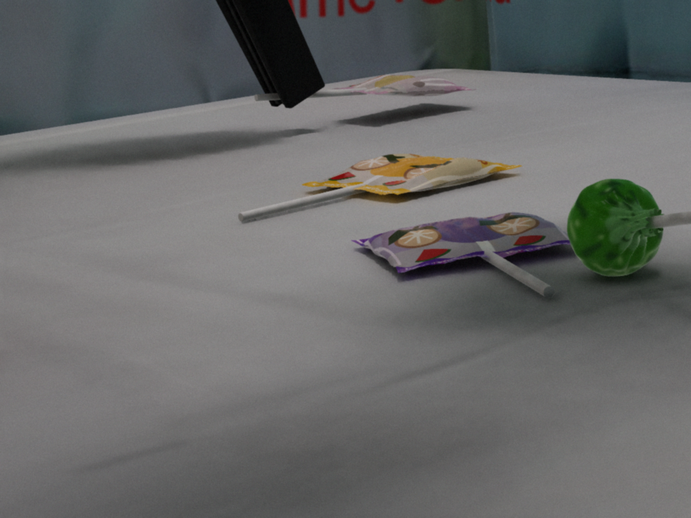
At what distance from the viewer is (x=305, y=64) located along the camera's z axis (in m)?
0.907

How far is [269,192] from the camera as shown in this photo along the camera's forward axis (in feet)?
2.473

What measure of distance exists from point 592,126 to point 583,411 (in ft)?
1.446

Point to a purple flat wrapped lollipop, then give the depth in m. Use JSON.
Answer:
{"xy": [451, 233], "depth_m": 0.593}

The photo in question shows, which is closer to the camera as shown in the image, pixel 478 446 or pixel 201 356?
pixel 478 446

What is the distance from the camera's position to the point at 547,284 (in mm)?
544

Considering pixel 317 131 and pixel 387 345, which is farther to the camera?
pixel 317 131

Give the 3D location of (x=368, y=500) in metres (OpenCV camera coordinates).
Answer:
(0.004, 0.046, 0.373)

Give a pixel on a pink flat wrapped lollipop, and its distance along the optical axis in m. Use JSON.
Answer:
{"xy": [426, 85], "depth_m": 0.930}

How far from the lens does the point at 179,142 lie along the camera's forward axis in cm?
93.0

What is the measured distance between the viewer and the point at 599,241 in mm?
533

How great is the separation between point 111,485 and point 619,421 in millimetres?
105

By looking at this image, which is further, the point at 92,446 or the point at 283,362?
the point at 283,362

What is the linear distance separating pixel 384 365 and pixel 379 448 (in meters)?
0.069

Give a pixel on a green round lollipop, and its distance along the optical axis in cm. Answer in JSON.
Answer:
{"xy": [607, 226], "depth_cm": 53.0}

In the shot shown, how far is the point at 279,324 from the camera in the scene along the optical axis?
52.7cm

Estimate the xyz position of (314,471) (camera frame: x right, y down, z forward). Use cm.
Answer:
(-0.6, 4.2, 39.4)

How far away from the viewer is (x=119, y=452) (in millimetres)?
422

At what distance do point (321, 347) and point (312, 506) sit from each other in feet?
0.420

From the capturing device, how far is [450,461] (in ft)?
1.285

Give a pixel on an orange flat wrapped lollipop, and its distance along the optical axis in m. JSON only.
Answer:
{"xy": [391, 170], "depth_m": 0.732}
